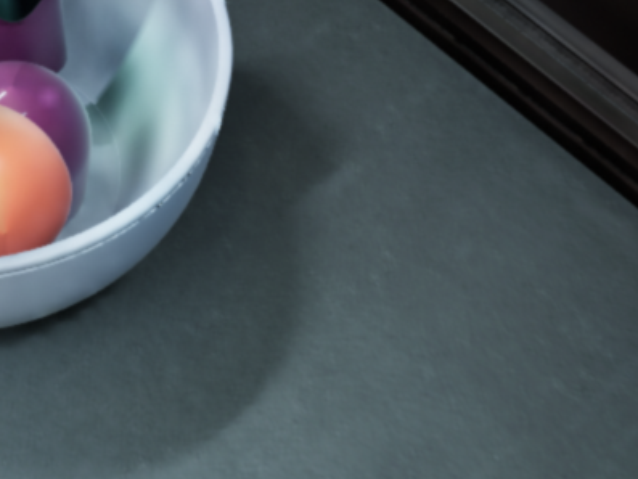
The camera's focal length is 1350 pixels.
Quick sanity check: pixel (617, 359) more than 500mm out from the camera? No.
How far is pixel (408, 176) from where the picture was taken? 353mm.
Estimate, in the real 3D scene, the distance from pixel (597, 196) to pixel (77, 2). 144mm.
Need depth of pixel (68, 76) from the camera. 348mm.
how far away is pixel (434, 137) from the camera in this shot 361mm.
